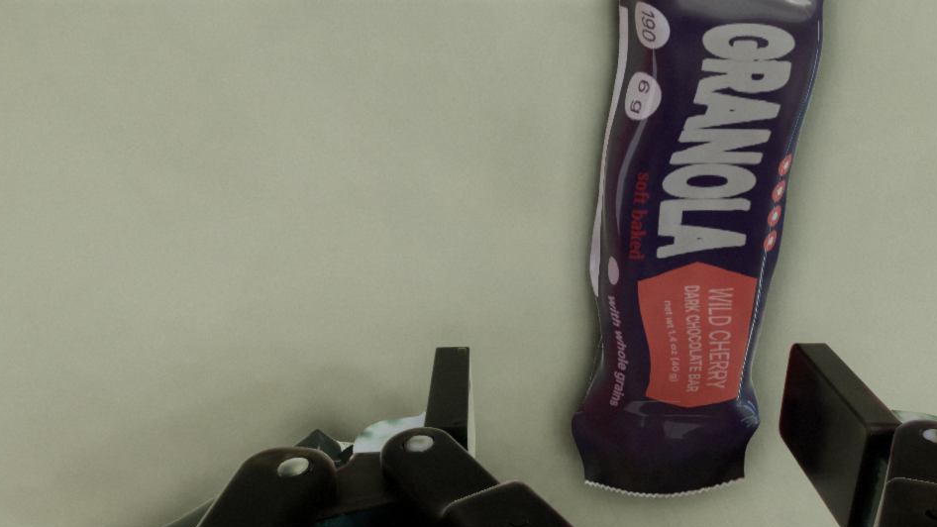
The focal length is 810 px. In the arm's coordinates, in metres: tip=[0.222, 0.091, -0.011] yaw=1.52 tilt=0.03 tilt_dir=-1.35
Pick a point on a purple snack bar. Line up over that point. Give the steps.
Purple snack bar: pixel (745, 105)
Spot straight below the gripper: (605, 309)
Offset right in the image ≈ 0.028 m
Offset up in the image ≈ 0.051 m
Image right, in the arm's axes = (cos(yaw), sin(yaw)) = (cos(1.52), sin(1.52)) = (0.051, 0.999)
Image up, in the arm's axes = (-sin(yaw), cos(yaw)) = (-0.999, 0.051)
Move = offset right * image right + offset up * image up = 0.028 * (0.051, 0.999) + 0.051 * (-0.999, 0.051) = (-0.050, 0.031) m
Goal = tip + move = (0.222, 0.091) + (-0.050, 0.031) = (0.172, 0.122) m
Length of the move = sqrt((-0.050)^2 + 0.031^2) = 0.059 m
Lined up before the move (within 0.02 m)? 0.059 >= 0.02, so no
